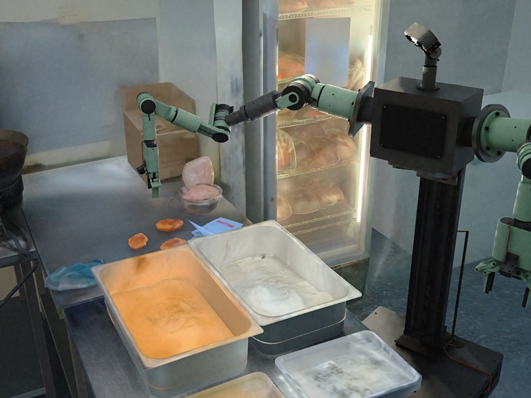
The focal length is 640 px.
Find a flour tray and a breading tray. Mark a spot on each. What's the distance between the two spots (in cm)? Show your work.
Flour tray: pixel (292, 319), depth ≈ 173.1 cm
Breading tray: pixel (208, 340), depth ≈ 177.3 cm
Difference in the image plane ≈ 23.7 cm
Depth difference = 177.3 - 173.1 = 4.2 cm
Straight-line distance = √(difference in the image plane² + depth difference²) = √(23.7² + 4.2²) = 24.1 cm
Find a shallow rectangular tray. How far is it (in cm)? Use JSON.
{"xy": [355, 377], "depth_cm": 167.6}
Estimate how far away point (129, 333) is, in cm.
164.9
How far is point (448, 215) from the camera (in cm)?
222.8
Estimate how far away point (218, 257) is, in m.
2.158
